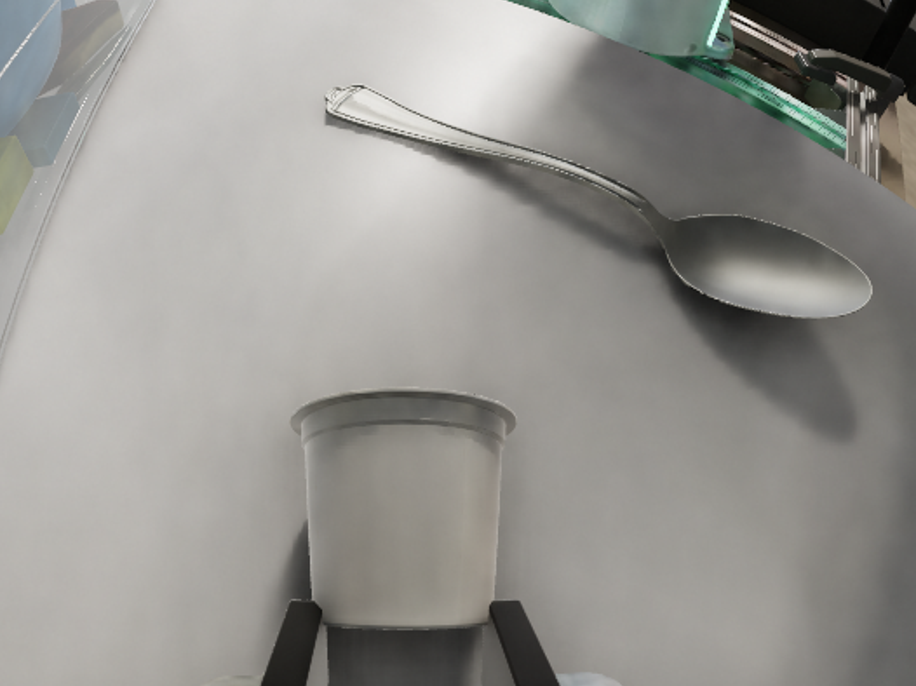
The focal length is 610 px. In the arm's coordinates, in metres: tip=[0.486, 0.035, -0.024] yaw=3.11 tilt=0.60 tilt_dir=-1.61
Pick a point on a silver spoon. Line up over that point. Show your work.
Silver spoon: at (742, 270)
Spot straight below the gripper: (400, 648)
Gap right in the image ≈ 0.122 m
Gap up in the image ≈ 0.115 m
Image right, in the arm's axes = (cos(yaw), sin(yaw)) = (cos(3.11), sin(3.11)) = (-1.000, 0.032)
Image up, in the arm's axes = (-sin(yaw), cos(yaw)) = (-0.032, -1.000)
Move = gap right × image right + gap up × image up = 0.122 × (-1.000, 0.032) + 0.115 × (-0.032, -1.000) = (-0.126, -0.111) m
Target = tip + move = (0.486, 0.035) + (-0.126, -0.111) = (0.360, -0.076) m
Distance to move = √((-0.126)² + (-0.111)²) = 0.168 m
Lined up before the move (within 0.02 m)? 0.168 ≥ 0.02, so no
